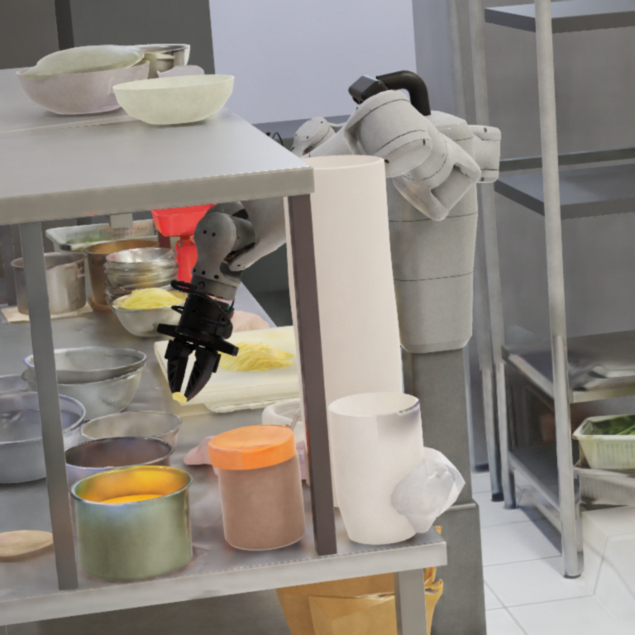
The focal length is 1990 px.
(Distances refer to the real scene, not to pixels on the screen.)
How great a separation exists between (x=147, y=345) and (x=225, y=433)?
1336 millimetres

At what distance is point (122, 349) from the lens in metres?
3.762

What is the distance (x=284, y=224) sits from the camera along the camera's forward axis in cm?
314.0

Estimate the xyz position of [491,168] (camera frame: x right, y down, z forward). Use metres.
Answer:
(0.349, -0.299, 3.992)

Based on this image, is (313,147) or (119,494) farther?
(313,147)

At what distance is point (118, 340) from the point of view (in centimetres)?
426.6

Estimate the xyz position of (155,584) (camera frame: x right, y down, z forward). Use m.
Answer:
(-0.224, 0.370, 2.766)

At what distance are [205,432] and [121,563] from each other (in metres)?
0.746

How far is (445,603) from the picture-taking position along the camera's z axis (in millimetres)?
3730

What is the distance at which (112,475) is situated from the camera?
2.900m

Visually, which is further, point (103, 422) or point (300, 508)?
point (103, 422)

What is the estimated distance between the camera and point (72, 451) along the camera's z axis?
119.55 inches

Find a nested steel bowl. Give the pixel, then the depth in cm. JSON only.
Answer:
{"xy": [145, 271], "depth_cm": 438.4}

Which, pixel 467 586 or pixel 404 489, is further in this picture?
pixel 467 586

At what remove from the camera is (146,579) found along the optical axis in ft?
9.090

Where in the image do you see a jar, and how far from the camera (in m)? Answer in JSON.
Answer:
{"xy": [269, 483], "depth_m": 2.820}

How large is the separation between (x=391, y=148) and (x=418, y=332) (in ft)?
1.949

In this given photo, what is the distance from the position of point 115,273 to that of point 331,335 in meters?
1.540

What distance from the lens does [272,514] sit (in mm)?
2835

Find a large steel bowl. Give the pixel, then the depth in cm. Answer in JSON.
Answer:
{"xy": [87, 368], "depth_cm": 378.0}
